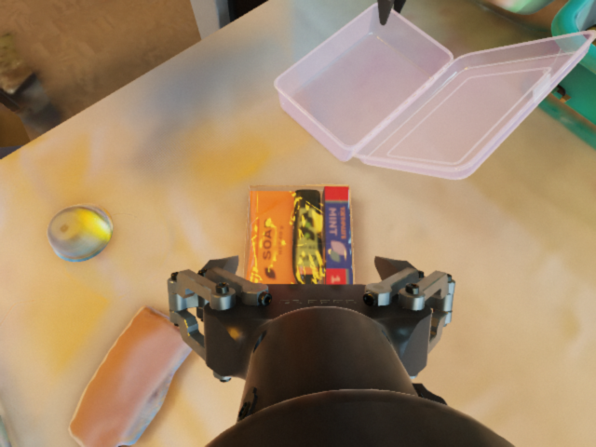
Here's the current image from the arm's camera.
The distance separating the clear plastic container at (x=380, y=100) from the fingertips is 0.202 metres.
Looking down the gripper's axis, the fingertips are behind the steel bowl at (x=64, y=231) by 0.027 metres.
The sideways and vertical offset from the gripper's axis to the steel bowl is 0.209 metres left and 0.015 metres up.
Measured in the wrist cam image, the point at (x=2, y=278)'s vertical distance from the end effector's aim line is 0.029 metres down.
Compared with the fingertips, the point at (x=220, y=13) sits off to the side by 0.125 metres left.
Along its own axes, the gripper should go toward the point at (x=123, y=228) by 0.171 metres left and 0.013 metres up.
